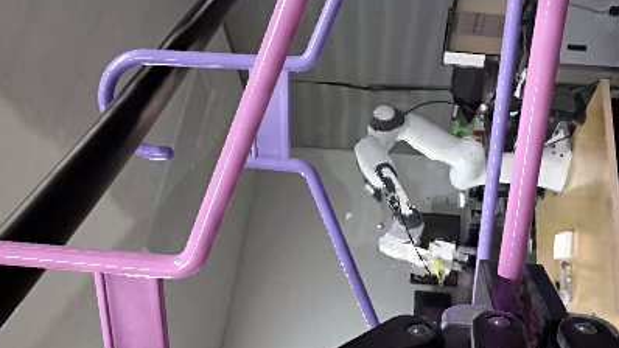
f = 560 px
Aligning with the light purple coat hanger seen at (276, 139). Lateral correction? Vertical correction?
Answer: Left 98 mm, up 23 mm
